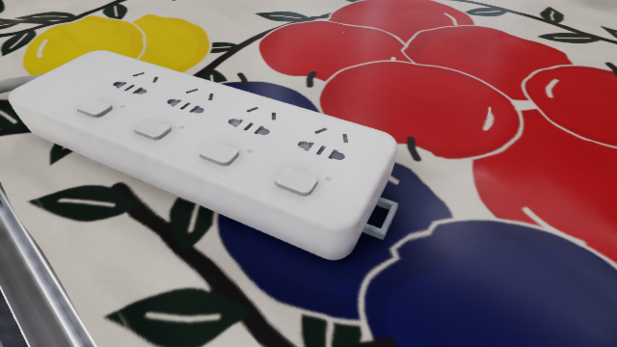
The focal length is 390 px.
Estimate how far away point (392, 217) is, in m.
0.19
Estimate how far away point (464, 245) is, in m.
0.18
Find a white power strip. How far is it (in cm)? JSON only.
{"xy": [209, 159], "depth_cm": 18.1}
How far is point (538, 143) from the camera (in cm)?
23.6
